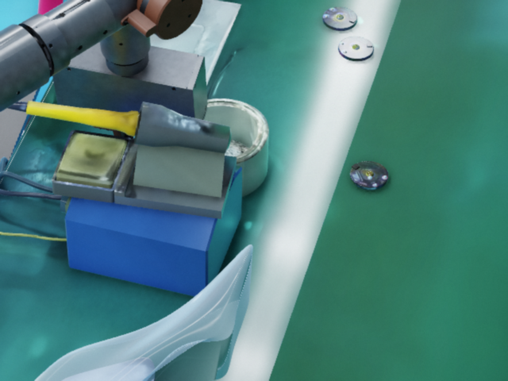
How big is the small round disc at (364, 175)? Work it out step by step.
True span ≈ 4.0 cm
Edge pixels: (350, 175), (388, 175)
Apparent span = 388 − 350 = 38 px
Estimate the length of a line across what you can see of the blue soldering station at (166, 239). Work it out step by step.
True span ≈ 17.1 cm
Edge pixels: (68, 256), (237, 227)
Apparent span = √((237 − 68)² + (256 − 227)²) = 171 px
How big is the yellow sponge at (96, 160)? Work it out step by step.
True span ≈ 5.6 cm
Edge pixels: (63, 156), (120, 164)
Apparent span = √((120 − 63)² + (164 − 156)²) = 58 px
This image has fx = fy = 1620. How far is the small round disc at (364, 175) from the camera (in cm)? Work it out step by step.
Depth = focal length × true span / apparent span = 1620 × 4.0 / 38 = 170.5 cm
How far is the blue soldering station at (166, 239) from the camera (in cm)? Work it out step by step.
Depth = focal length × true span / apparent span = 1620 × 17.1 / 171 = 162.0 cm
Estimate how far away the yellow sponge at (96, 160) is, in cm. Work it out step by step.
Depth = focal length × true span / apparent span = 1620 × 5.6 / 58 = 156.4 cm
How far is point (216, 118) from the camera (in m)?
1.715
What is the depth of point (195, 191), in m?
1.540
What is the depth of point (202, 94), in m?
1.597
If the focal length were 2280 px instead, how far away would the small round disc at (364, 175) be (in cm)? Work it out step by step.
Depth = focal length × true span / apparent span = 2280 × 4.0 / 38 = 240.0 cm
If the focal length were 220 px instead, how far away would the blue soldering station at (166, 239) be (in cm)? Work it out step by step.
Depth = focal length × true span / apparent span = 220 × 17.1 / 171 = 22.0 cm
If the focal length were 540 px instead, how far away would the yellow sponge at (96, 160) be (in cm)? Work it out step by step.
Depth = focal length × true span / apparent span = 540 × 5.6 / 58 = 52.1 cm
